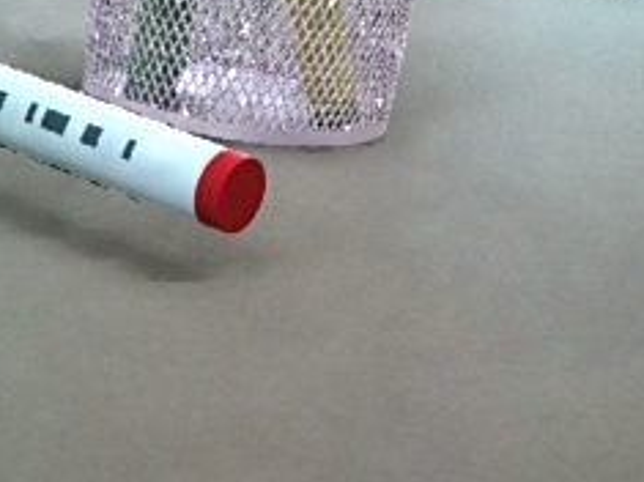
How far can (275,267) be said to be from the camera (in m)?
0.309

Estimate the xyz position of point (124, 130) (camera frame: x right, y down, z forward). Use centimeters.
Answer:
(-3.6, -2.0, 29.8)

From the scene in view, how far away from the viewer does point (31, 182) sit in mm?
336

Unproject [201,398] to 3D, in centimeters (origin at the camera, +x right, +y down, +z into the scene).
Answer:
(-1.8, 2.3, 24.4)

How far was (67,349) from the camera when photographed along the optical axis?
9.99 inches

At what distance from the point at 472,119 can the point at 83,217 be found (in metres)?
0.170

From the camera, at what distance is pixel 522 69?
547 millimetres

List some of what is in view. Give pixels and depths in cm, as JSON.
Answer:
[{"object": "pink pen holder", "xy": [223, 119], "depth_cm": 40.5}, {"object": "red capped marker", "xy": [209, 173], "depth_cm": 28.7}]

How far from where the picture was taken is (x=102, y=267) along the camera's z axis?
29.3 cm

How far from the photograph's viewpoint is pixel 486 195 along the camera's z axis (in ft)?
1.259

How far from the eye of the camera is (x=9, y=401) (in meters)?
0.232

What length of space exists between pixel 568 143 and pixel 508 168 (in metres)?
0.044

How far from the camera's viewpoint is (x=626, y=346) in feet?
0.977
